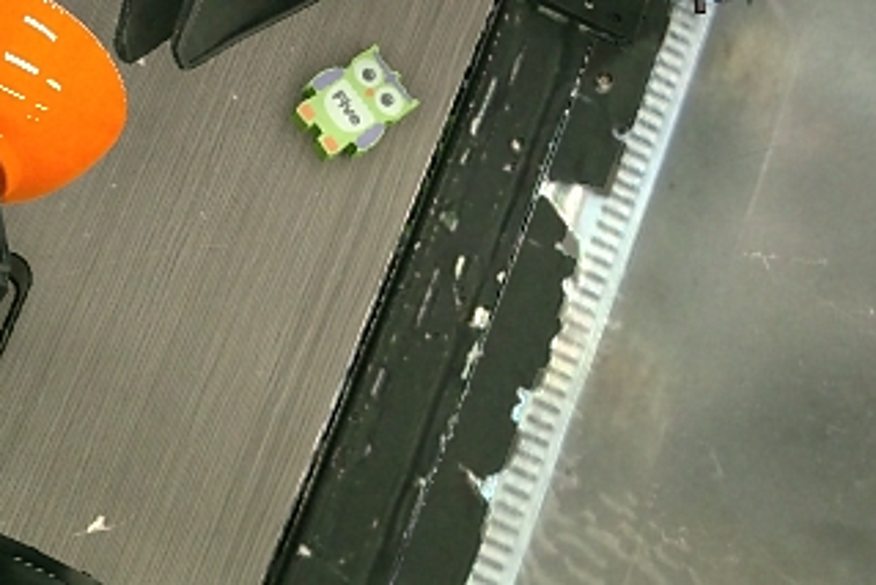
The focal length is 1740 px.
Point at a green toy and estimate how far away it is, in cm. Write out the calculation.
Position in the image: (350, 105)
Opposite edges: (313, 136), (393, 71)
Size in pixels = √((393 − 313)² + (136 − 71)²) = 103 px
Actual size ≈ 6.5 cm
Distance = focal length × actual size / size in pixels = 1740 × 6.5 / 103 = 109.8 cm
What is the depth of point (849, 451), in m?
1.082
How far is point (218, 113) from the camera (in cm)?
106.7
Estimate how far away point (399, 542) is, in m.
1.013
